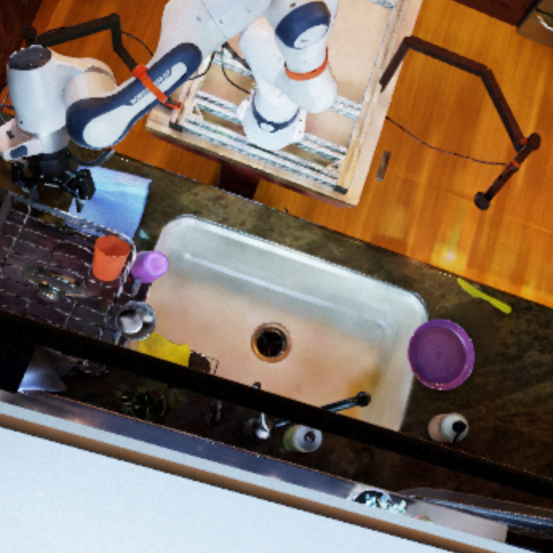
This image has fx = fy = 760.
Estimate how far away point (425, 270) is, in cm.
202.0
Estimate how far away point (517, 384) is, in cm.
201.2
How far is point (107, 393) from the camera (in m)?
1.74
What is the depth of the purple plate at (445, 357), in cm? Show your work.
Actual size ~ 18.2 cm
Edges: (441, 319), (441, 389)
Size in the image = 389 - 319 = 70 px
Distance from the camera = focal length * actual size / size in the image = 760 * 18.2 / 70 = 197.6 cm
